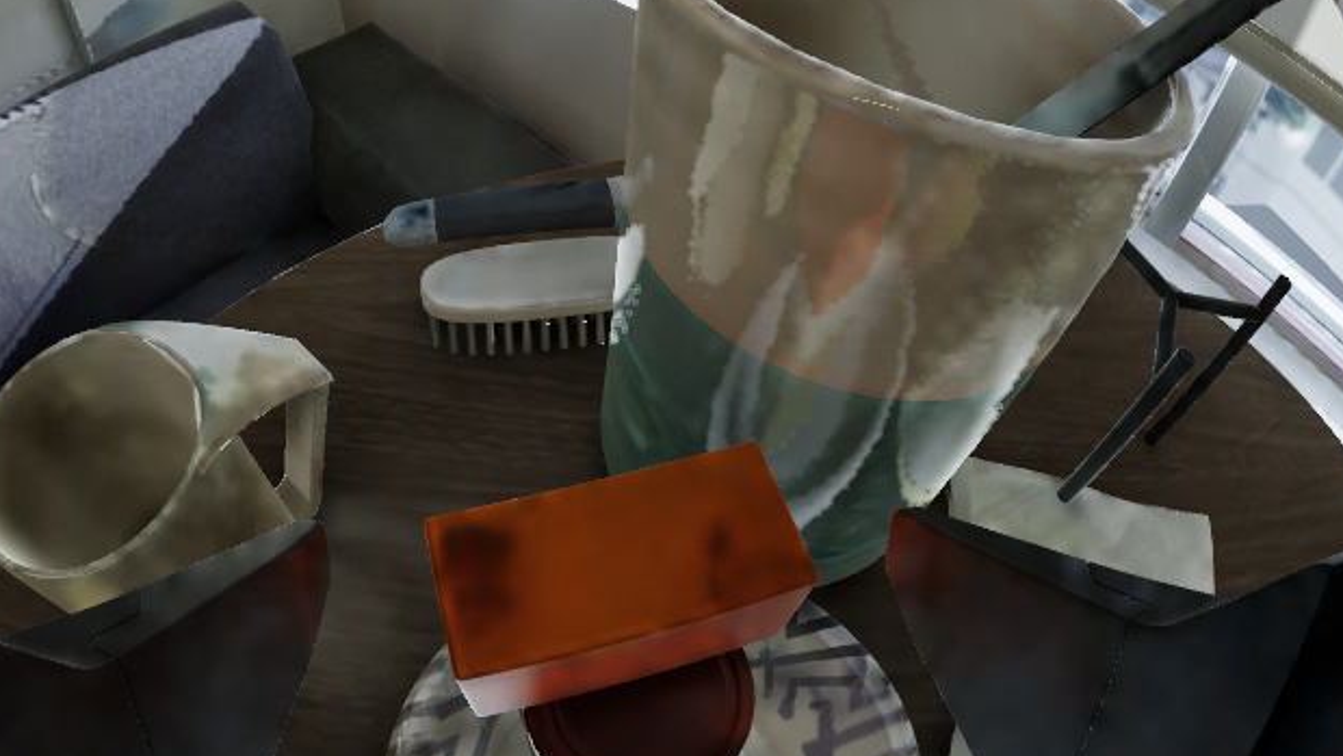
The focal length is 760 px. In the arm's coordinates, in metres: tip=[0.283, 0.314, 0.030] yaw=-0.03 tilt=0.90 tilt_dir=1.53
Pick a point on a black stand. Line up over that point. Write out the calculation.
Black stand: pixel (1177, 300)
Spot straight below the gripper: (612, 573)
Gap right in the picture ≈ 0.218 m
Gap up in the picture ≈ 0.098 m
Picture right, in the arm's axes = (cos(yaw), sin(yaw)) = (cos(-0.03), sin(-0.03)) = (1.000, -0.030)
Picture up, in the arm's axes = (-sin(yaw), cos(yaw)) = (0.030, 1.000)
Move = gap right * picture right + gap up * picture up = 0.218 * (1.000, -0.030) + 0.098 * (0.030, 1.000) = (0.221, 0.091) m
Goal = tip + move = (0.283, 0.314) + (0.221, 0.091) = (0.504, 0.405) m
Distance to move = sqrt(0.221^2 + 0.091^2) = 0.239 m
Already lined up (within 0.02 m)? 0.239 >= 0.02, so no
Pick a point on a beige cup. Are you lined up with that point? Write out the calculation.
Beige cup: pixel (46, 486)
Spot straight below the gripper: (612, 573)
Gap right in the picture ≈ -0.169 m
Gap up in the picture ≈ 0.047 m
Picture right, in the arm's axes = (cos(yaw), sin(yaw)) = (cos(-0.03), sin(-0.03)) = (1.000, -0.030)
Picture up, in the arm's axes = (-sin(yaw), cos(yaw)) = (0.030, 1.000)
Move = gap right * picture right + gap up * picture up = -0.169 * (1.000, -0.030) + 0.047 * (0.030, 1.000) = (-0.168, 0.052) m
Goal = tip + move = (0.283, 0.314) + (-0.168, 0.052) = (0.115, 0.366) m
Distance to move = sqrt((-0.168)^2 + 0.052^2) = 0.176 m
Lined up (within 0.02 m)? 0.176 >= 0.02, so no
